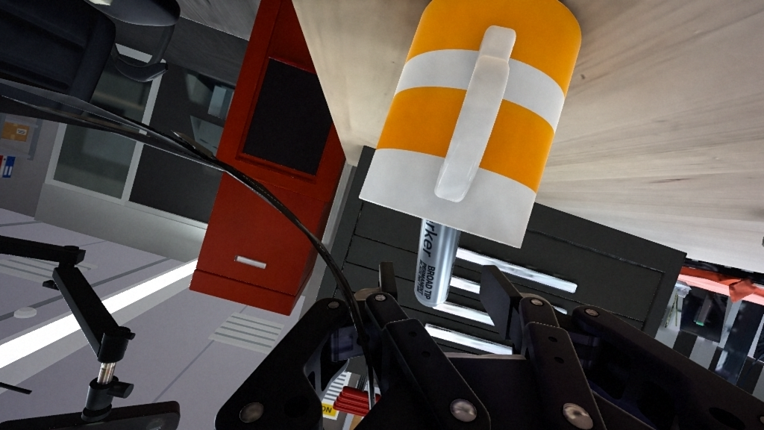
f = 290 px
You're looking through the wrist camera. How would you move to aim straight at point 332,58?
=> 2.6 inches to the left and 5.1 inches up.
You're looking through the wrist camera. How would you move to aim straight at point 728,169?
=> 7.1 inches to the right and 2.3 inches up.
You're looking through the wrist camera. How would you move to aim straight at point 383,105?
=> 1.1 inches to the left and 4.1 inches up.
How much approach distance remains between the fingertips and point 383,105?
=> 5.2 inches or so.
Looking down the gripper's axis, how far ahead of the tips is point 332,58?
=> Roughly 2.7 inches ahead of the tips.
